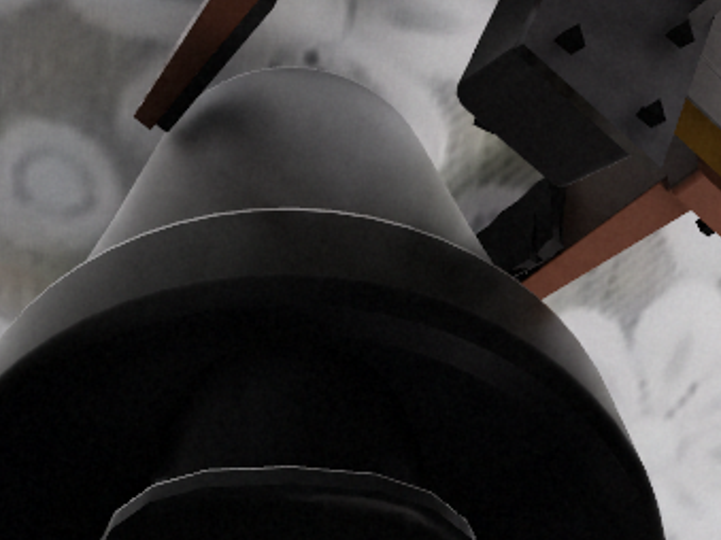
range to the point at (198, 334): 10.2cm.
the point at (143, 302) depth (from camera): 10.3cm.
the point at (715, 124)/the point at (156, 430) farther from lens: The point at (715, 124).
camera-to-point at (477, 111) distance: 15.5cm.
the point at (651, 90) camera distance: 15.1cm.
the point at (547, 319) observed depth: 12.1cm.
